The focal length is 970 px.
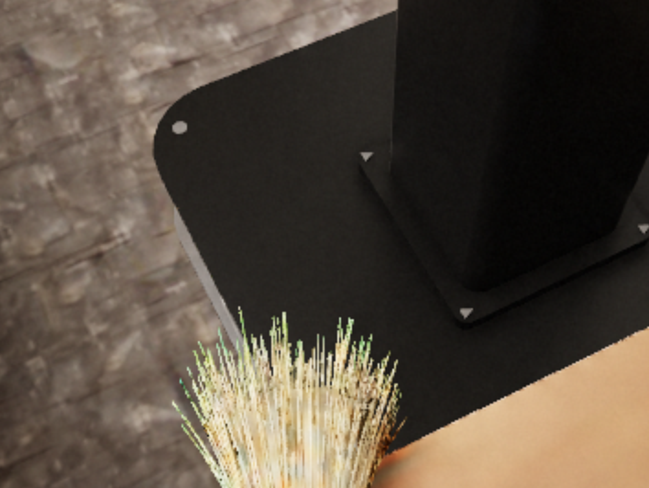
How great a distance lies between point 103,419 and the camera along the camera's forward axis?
1093 mm

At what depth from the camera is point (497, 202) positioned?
2.036ft

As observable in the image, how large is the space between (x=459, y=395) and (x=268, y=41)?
2.623ft

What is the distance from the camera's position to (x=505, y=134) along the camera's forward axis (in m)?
0.562

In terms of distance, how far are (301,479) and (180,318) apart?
99.5 cm

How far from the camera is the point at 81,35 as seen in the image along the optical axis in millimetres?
1387

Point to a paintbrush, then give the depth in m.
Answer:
[316, 432], 0.178 m

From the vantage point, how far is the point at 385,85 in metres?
0.844

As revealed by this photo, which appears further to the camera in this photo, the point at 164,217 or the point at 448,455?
the point at 164,217

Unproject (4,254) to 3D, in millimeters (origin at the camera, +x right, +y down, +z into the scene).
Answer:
(-392, 13, 1209)

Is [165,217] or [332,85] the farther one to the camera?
[165,217]

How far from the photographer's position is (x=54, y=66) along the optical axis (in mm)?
1359

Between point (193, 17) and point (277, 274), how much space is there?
0.745 meters

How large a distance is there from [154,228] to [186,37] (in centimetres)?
31.0

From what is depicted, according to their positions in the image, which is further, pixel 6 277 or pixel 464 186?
pixel 6 277

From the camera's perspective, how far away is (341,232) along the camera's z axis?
0.769 metres

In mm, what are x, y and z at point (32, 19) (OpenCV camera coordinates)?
(-409, -313, 1405)

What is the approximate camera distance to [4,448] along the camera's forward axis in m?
1.079
